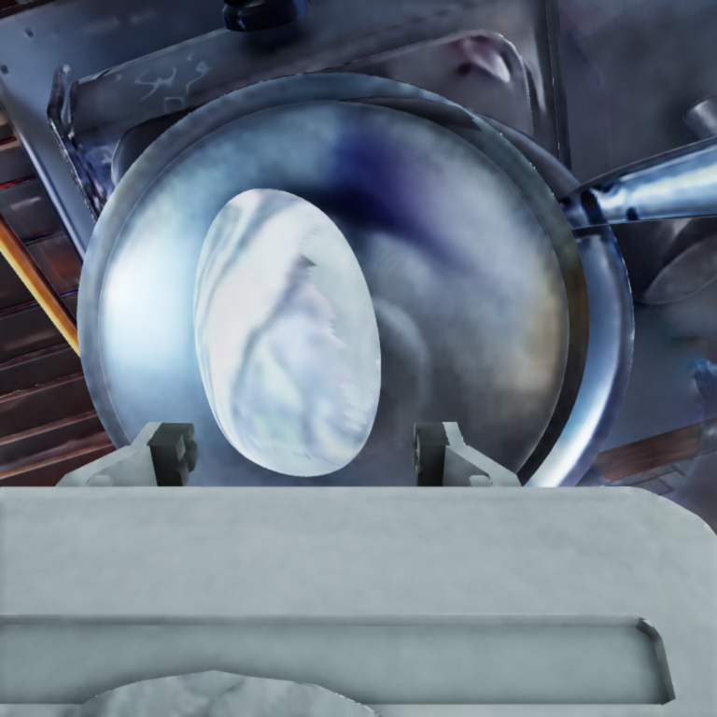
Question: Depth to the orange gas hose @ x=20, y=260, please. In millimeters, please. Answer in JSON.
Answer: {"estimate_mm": 373}

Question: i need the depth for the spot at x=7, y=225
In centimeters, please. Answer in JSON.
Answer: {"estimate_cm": 36.6}

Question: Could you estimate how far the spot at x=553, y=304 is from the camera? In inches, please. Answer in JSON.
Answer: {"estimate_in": 9.3}

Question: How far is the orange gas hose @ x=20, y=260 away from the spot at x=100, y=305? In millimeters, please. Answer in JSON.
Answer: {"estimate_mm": 194}

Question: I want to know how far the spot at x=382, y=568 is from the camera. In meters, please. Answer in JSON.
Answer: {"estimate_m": 0.099}

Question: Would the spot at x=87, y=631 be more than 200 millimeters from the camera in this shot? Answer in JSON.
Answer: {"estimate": false}

